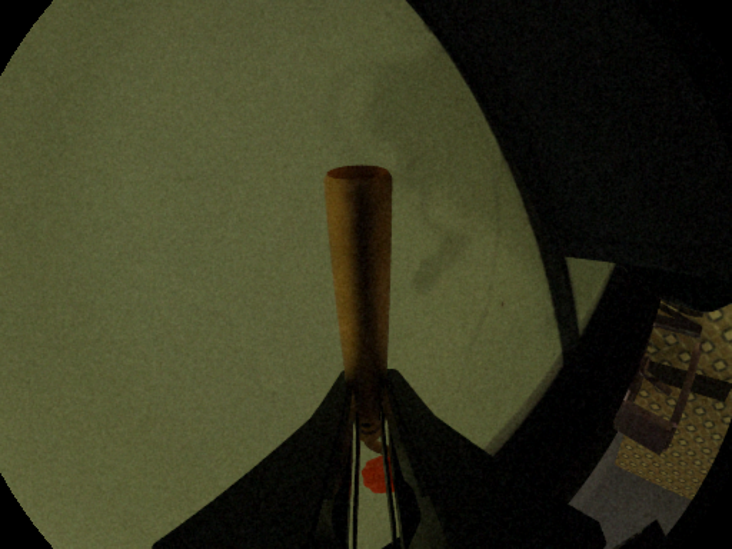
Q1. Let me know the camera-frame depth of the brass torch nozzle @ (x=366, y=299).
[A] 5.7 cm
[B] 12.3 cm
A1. A

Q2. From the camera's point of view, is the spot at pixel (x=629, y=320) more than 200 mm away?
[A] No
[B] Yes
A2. B

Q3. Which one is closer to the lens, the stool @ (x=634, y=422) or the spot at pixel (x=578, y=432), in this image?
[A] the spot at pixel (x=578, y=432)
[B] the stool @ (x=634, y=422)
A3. A

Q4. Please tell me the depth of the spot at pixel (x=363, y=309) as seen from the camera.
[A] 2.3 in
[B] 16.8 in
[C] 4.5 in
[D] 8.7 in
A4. A

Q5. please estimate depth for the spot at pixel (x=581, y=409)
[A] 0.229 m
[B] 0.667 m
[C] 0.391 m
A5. C

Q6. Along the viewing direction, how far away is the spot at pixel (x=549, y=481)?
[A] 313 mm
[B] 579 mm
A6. A

